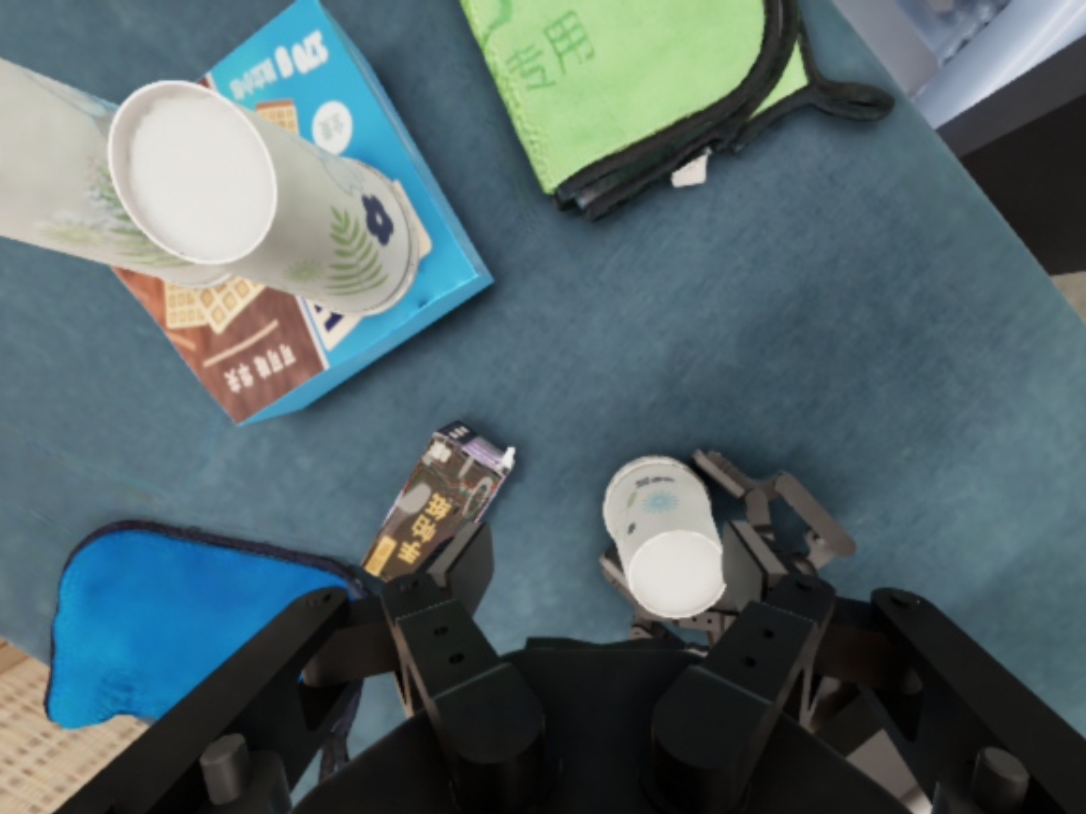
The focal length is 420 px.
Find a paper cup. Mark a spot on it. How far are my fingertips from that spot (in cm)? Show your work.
Where the fingertips would meet: at (606, 543), depth: about 15.1 cm
Paper cup: at (646, 491), depth: about 23.9 cm
Ahead = object depth - fingertip depth = 23.9 - 15.1 = 8.8 cm
Right of the fingertips: about 2.5 cm
Down from the fingertips: about -0.9 cm
Total distance = sqrt(ahead^2 + right^2 + down^2) = sqrt(8.8^2 + 2.5^2 + (-0.9)^2) = 9.2 cm
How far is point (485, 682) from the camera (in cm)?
6.2
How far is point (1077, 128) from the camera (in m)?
0.291
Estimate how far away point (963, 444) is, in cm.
27.9
